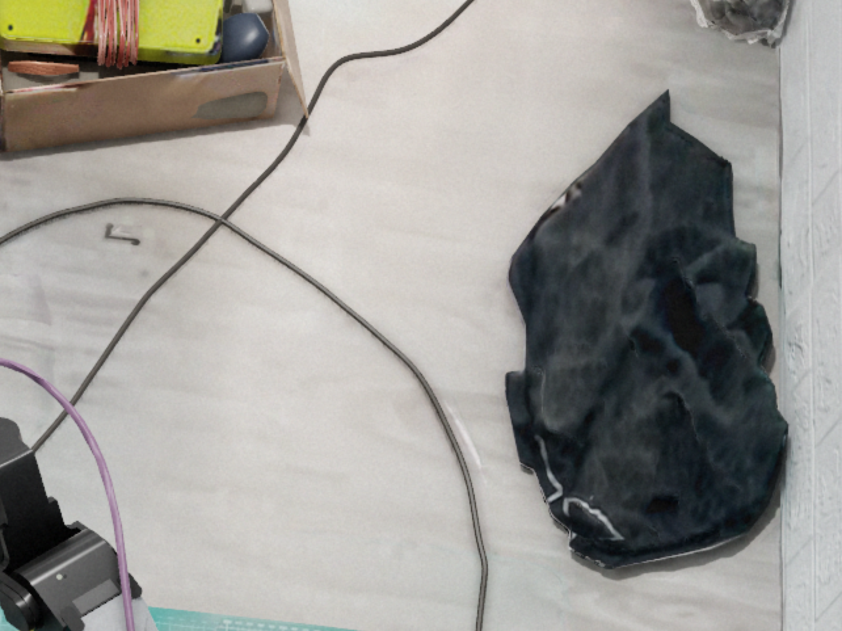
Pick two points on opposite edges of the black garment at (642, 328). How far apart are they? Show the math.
True size ≈ 26.4 cm
Edge pixels: (523, 351), (763, 306)
Size in the image = √((763 - 523)² + (351 - 306)²) = 244 px
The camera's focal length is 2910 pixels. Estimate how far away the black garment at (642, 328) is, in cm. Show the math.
Depth = focal length × true size / size in the image = 2910 × 26.4 / 244 = 314.9 cm
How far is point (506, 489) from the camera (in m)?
2.946
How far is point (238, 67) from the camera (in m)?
3.020
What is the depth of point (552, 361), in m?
2.959
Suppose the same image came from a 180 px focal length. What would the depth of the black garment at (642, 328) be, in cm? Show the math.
Depth = focal length × true size / size in the image = 180 × 26.4 / 244 = 19.5 cm
